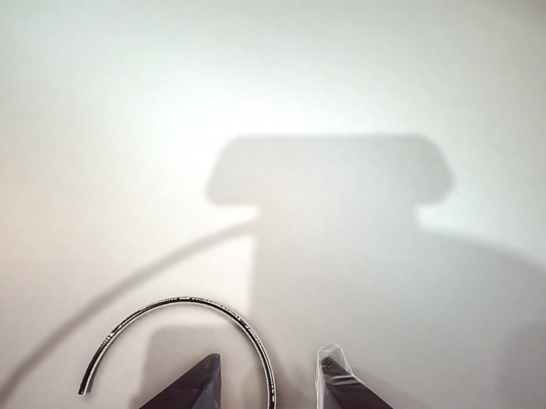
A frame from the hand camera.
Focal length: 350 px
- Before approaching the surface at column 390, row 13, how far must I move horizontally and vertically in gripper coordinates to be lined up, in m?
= right by 0.050 / up by 0.116
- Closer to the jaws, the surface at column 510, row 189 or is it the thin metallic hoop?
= thin metallic hoop
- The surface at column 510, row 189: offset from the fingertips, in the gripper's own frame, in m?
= right by 0.081 / up by 0.045 / forward by 0.035
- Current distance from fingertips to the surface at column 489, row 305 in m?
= 0.069
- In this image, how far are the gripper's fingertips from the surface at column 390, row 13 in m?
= 0.147
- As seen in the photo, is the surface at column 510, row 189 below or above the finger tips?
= above
